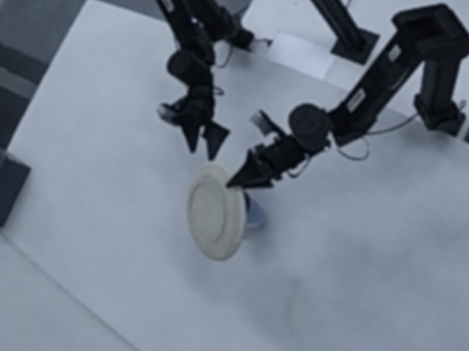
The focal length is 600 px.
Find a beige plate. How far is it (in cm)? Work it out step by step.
Position in the image: (216, 225)
Opposite edges: (215, 161), (215, 261)
Size in the image = 261 - 161 = 100 px
Physical size ~ 19.3 cm
Depth = focal length * physical size / size in the image = 600 * 19.3 / 100 = 115.8 cm
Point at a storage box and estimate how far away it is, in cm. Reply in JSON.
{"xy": [3, 188], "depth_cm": 171.9}
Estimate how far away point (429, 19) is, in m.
0.875
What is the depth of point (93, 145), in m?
1.669
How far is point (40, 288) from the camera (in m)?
1.528
